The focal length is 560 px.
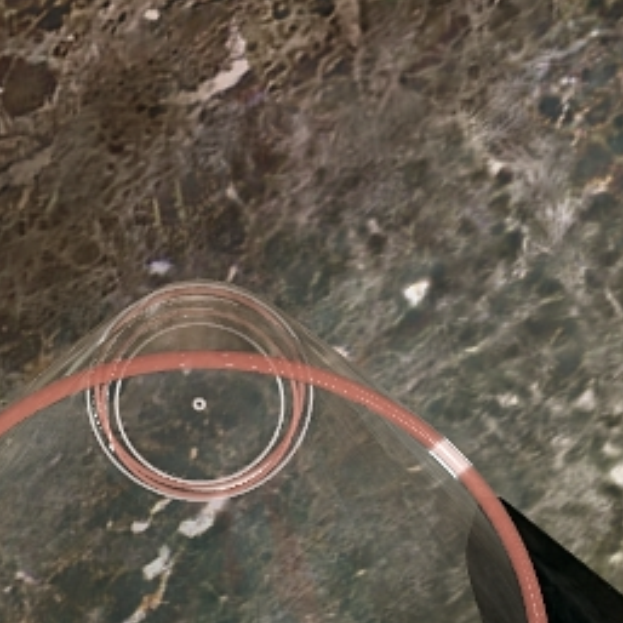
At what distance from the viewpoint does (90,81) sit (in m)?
0.129

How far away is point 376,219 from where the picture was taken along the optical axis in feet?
0.512

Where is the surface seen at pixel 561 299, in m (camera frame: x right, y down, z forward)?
(0.062, -0.008, 0.173)

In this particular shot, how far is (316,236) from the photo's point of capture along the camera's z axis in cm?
15.4

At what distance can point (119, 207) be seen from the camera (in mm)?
140

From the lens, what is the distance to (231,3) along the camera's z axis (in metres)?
0.131

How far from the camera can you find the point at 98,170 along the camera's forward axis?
13.6 cm

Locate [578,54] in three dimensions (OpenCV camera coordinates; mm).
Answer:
(65, -70, 155)

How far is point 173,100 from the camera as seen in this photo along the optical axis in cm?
13.5

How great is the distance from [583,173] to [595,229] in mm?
15

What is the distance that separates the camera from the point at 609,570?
0.656 feet

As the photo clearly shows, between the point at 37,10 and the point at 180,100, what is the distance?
44 mm

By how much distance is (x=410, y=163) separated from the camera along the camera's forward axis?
0.504 ft

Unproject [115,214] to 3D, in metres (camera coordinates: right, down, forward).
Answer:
(-0.054, -0.028, 0.140)
